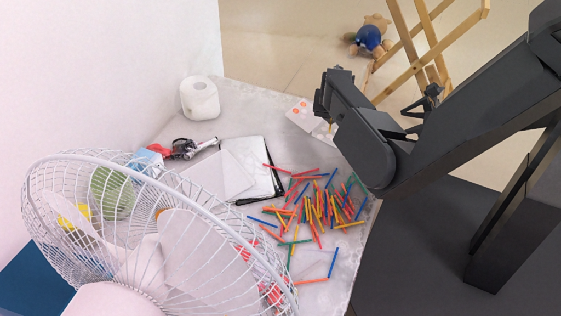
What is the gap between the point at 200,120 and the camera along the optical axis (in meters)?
1.144

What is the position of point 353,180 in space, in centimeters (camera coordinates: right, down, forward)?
(17.9, 5.6, 100.4)

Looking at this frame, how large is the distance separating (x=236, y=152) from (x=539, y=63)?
70.9cm

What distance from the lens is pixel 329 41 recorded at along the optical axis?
2378mm

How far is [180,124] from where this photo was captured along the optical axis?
44.57 inches

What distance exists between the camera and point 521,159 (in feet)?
5.702

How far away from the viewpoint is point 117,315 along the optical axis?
15.23 inches

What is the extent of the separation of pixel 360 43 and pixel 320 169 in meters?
1.391

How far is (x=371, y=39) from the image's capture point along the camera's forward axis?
2.195 m

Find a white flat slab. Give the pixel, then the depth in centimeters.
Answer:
[243,151], 104.7 centimeters

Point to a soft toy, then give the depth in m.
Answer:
(366,45), 2.194 m

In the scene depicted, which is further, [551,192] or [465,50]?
[465,50]

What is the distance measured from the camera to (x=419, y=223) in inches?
46.72

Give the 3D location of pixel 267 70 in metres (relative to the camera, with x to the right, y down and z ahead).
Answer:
(-0.071, -0.463, 2.153)

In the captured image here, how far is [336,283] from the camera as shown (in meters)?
0.811

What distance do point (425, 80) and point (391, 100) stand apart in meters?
0.371

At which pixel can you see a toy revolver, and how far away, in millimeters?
[189,151], 1026 millimeters

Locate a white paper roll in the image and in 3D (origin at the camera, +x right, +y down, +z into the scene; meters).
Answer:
(200, 91), at (-0.216, -0.179, 1.094)

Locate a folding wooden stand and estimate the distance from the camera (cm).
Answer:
[423, 15], 183.5 cm

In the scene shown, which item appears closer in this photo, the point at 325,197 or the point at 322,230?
the point at 322,230

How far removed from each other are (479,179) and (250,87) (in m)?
1.030

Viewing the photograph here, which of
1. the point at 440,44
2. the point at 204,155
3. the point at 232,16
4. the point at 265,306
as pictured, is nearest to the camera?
the point at 265,306
